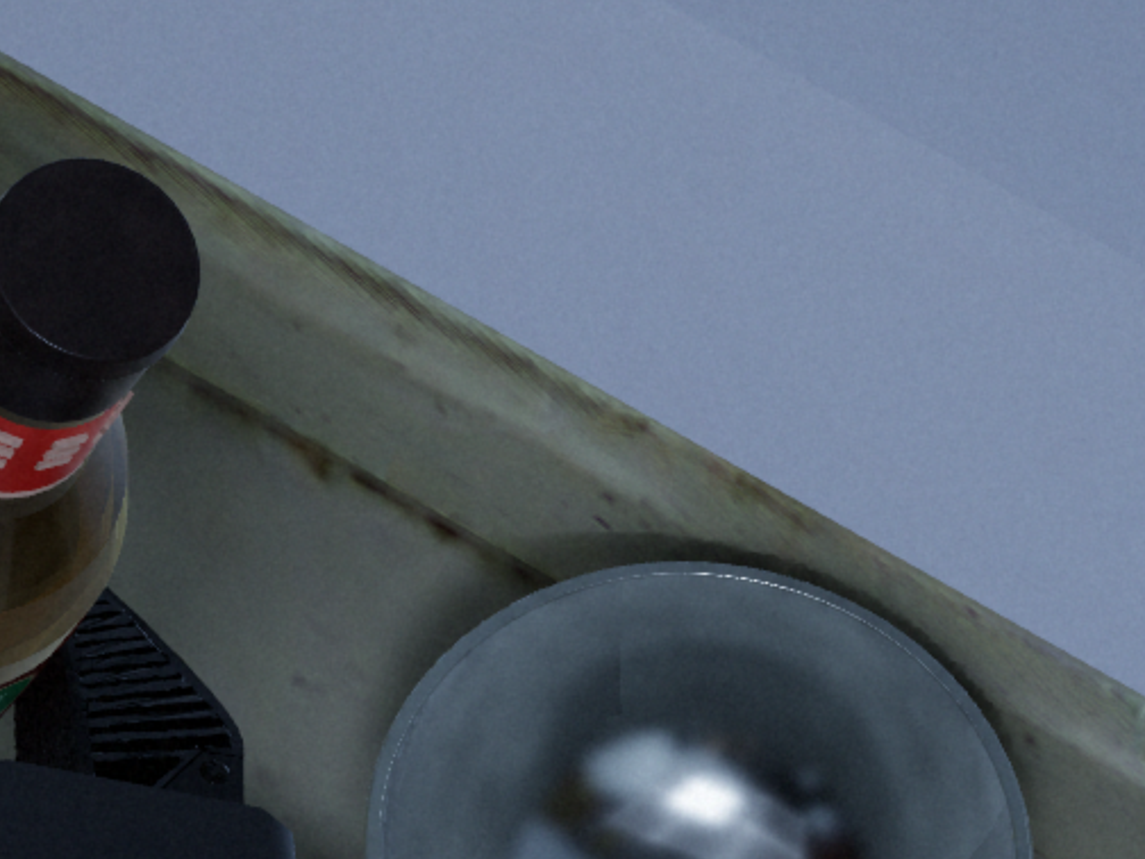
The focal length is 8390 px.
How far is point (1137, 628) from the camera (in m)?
0.585
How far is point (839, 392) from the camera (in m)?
0.583
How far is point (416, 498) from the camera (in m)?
1.489
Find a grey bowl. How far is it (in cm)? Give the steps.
Pixel: (698, 807)
Edges: (364, 854), (1033, 854)
Span in the image = 1033 - 364 = 669 px
Actual span ≈ 11.2 cm
Depth = focal length × actual span / span in the image = 8390 × 11.2 / 669 = 140.5 cm
